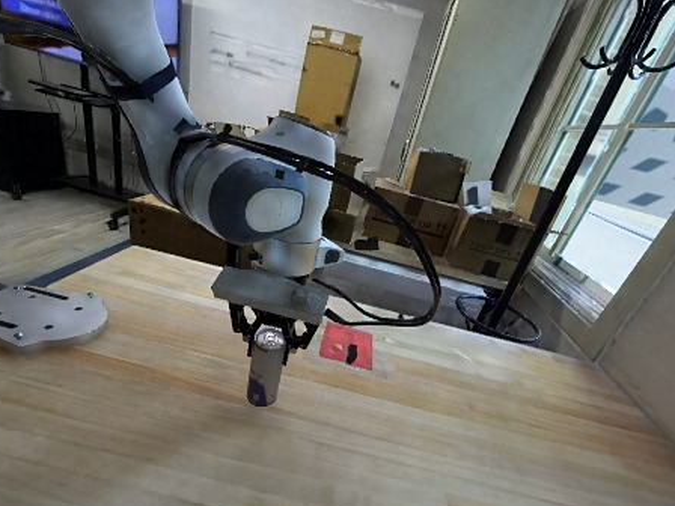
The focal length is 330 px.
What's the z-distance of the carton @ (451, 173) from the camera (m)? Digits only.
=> 1.60
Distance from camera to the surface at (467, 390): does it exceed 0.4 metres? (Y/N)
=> Y
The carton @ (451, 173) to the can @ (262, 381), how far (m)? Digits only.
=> 1.41
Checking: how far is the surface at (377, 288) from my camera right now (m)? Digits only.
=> 1.55
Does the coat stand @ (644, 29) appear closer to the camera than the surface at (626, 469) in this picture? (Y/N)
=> N
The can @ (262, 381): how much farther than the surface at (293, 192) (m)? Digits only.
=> 0.16
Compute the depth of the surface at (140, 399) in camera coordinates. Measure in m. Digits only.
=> 0.53
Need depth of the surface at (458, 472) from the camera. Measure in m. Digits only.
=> 0.53
